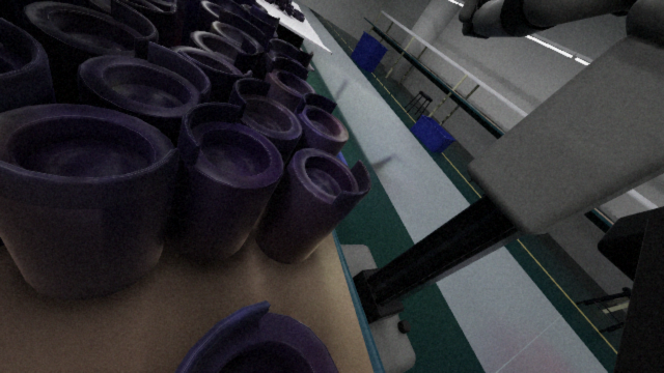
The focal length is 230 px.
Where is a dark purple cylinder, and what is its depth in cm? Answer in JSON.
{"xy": [102, 224], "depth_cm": 4.5}
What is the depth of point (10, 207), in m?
0.038
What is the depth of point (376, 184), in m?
1.891
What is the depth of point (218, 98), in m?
0.090
